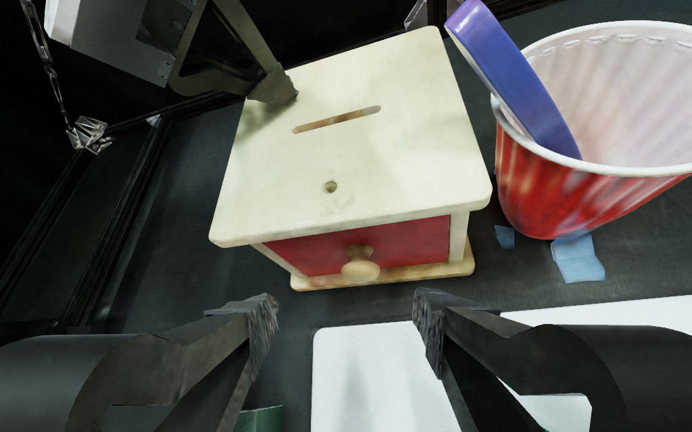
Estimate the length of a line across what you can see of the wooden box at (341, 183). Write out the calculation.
Physical size ≈ 15.0 cm
Edge pixels: (211, 225), (477, 141)
Size in the image = √((477 - 211)² + (225 - 141)²) = 279 px
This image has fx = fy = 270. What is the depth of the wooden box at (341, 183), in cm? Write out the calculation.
Distance from the camera = focal length · physical size / size in the image = 270 · 15.0 / 279 = 14.5 cm
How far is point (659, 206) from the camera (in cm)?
19.4
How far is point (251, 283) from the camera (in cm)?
26.1
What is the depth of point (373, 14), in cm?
35.6
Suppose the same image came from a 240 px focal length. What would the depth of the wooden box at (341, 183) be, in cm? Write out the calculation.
Distance from the camera = focal length · physical size / size in the image = 240 · 15.0 / 279 = 12.9 cm
